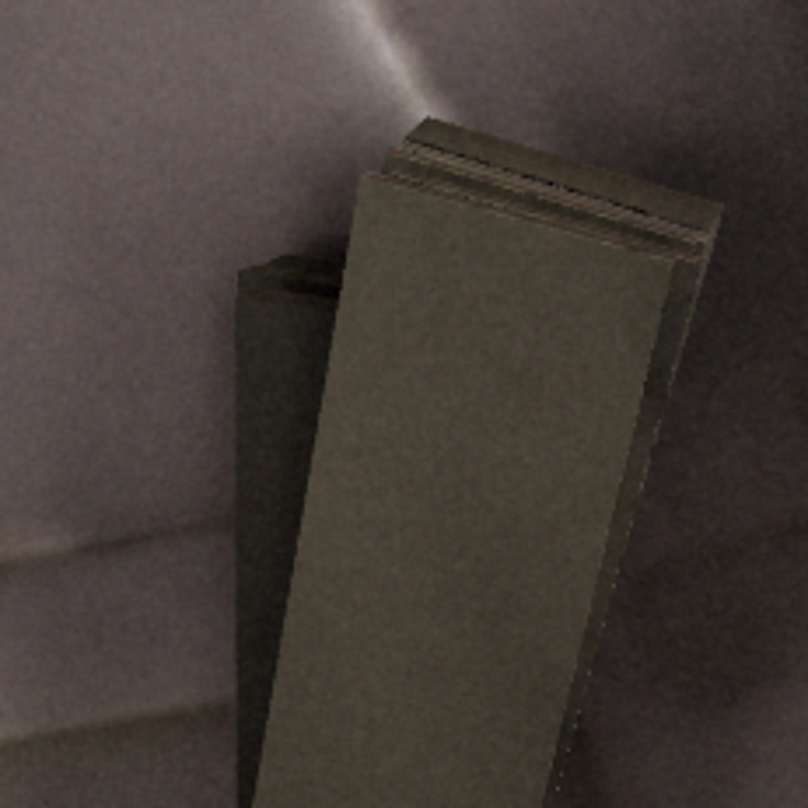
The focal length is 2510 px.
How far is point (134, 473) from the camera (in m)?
0.370
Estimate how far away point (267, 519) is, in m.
0.345
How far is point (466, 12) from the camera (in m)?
0.324
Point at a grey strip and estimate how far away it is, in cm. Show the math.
Position in the image: (431, 606)
Opposite edges: (294, 570), (583, 639)
Apparent span = √((583 − 294)² + (639 − 570)²) = 297 px
Physical span ≈ 3.9 cm
Distance from the camera = focal length × physical span / apparent span = 2510 × 3.9 / 297 = 33.0 cm
